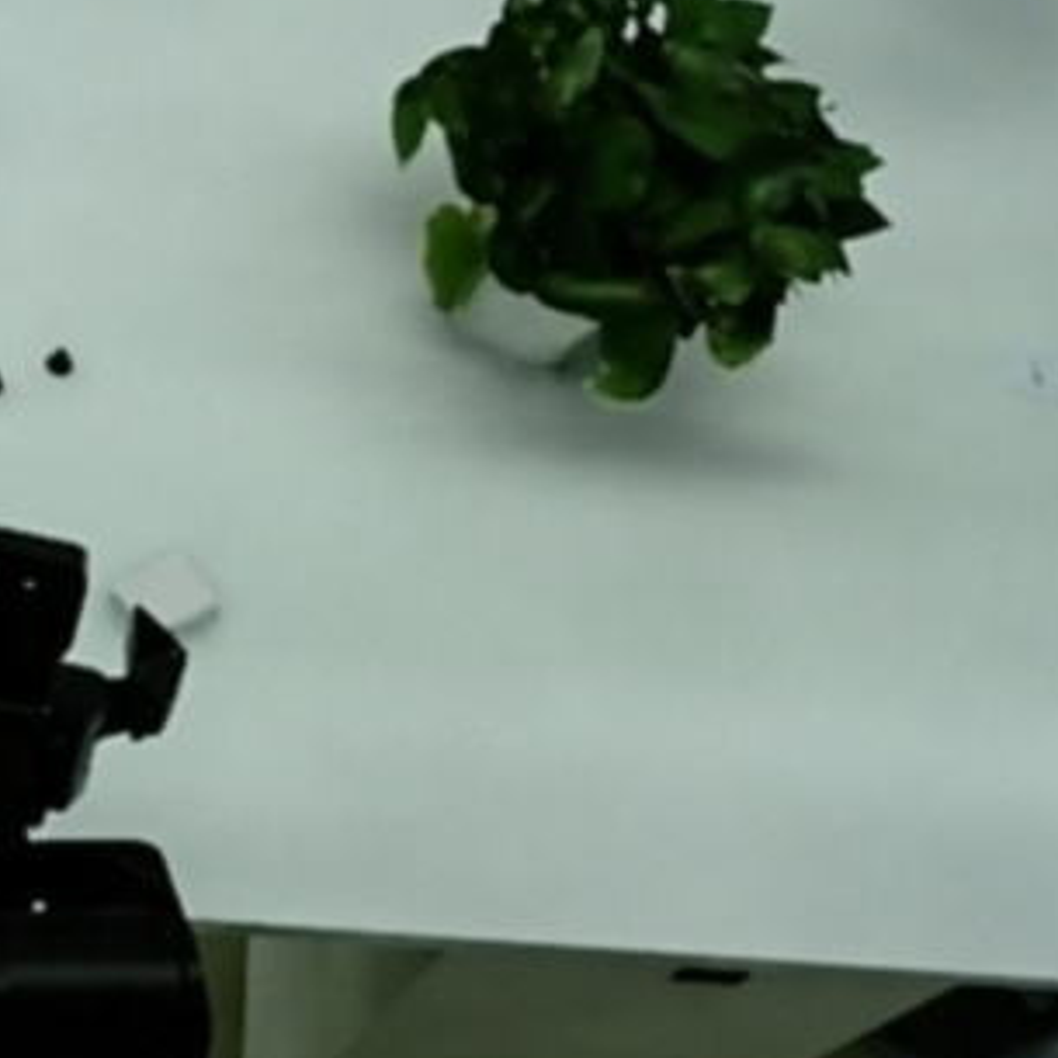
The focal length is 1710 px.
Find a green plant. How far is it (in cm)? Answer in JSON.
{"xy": [612, 178], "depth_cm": 117.6}
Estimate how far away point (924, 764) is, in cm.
135.9
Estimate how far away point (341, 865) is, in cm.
111.8
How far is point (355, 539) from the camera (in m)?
1.237
